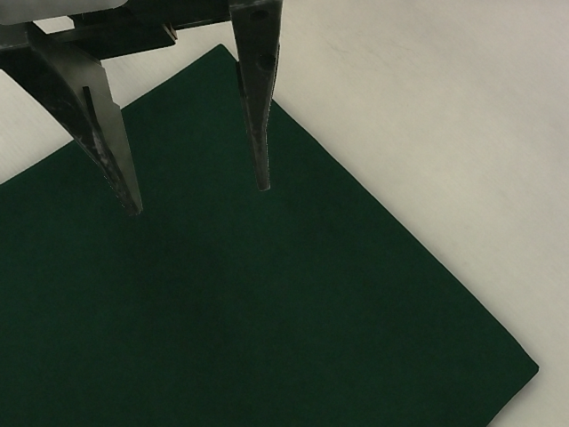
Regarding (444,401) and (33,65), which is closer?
(33,65)

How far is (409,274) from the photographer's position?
1.518ft

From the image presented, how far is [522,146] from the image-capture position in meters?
0.538

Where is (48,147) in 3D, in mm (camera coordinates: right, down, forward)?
(-183, -51, 480)

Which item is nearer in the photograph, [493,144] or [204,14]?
[204,14]

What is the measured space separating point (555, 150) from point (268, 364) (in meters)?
0.314

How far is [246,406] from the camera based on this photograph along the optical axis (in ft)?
1.375

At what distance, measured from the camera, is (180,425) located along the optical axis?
1.341 ft

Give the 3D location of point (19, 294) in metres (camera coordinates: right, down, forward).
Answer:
(-0.184, 0.056, 0.428)

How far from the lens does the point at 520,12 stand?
598 millimetres

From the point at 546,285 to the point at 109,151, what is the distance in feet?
1.186

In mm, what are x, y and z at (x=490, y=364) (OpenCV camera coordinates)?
(148, 108, 445)

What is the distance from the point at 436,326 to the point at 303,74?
0.239m

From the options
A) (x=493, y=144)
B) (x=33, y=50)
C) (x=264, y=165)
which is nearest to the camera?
(x=33, y=50)

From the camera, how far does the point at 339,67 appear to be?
1.789 feet

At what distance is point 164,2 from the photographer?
23.9cm

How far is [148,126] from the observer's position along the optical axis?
0.488 meters

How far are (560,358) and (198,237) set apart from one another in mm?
287

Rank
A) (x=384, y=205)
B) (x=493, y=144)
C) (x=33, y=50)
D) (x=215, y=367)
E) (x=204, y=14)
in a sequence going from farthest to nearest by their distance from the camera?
(x=493, y=144) > (x=384, y=205) > (x=215, y=367) > (x=204, y=14) > (x=33, y=50)

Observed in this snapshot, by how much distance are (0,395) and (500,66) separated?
489 millimetres

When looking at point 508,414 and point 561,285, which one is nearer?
point 508,414

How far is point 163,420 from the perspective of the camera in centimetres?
40.9

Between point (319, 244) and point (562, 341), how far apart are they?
0.654 ft
